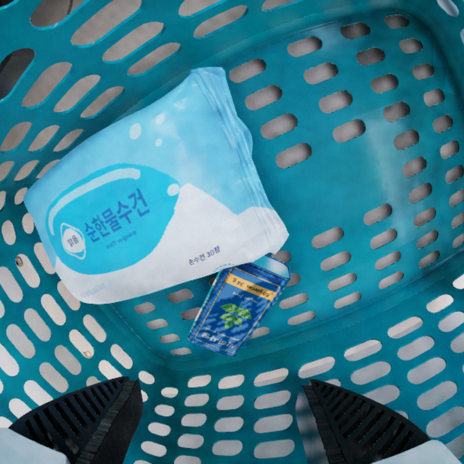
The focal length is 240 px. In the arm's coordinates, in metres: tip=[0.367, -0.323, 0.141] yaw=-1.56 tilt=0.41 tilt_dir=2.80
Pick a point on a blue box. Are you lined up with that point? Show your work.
Blue box: at (259, 280)
Where the gripper would land: (231, 325)
Offset right in the picture ≈ 0.015 m
Offset up in the picture ≈ 0.036 m
Picture right, in the arm's axes = (cos(yaw), sin(yaw)) = (cos(-1.56), sin(-1.56)) = (0.011, -1.000)
Picture up, in the arm's axes = (-sin(yaw), cos(yaw)) = (1.000, 0.011)
Move = offset right × picture right + offset up × picture up = 0.015 × (0.011, -1.000) + 0.036 × (1.000, 0.011) = (0.036, -0.015) m
New position = tip + move = (0.367, -0.323) + (0.036, -0.015) = (0.403, -0.338) m
Distance to move = √(0.036² + (-0.015)²) = 0.039 m
Lined up (within 0.02 m)? 0.039 ≥ 0.02, so no
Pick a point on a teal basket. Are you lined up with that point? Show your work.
Teal basket: at (350, 187)
Where the gripper would land: (231, 325)
Offset right in the picture ≈ 0.067 m
Offset up in the picture ≈ 0.087 m
Picture right, in the arm's axes = (cos(yaw), sin(yaw)) = (cos(-1.56), sin(-1.56)) = (0.011, -1.000)
Picture up, in the arm's axes = (-sin(yaw), cos(yaw)) = (1.000, 0.011)
Move = offset right × picture right + offset up × picture up = 0.067 × (0.011, -1.000) + 0.087 × (1.000, 0.011) = (0.088, -0.066) m
New position = tip + move = (0.367, -0.323) + (0.088, -0.066) = (0.455, -0.389) m
Distance to move = √(0.088² + (-0.066)²) = 0.110 m
Lined up (within 0.02 m)? 0.110 ≥ 0.02, so no
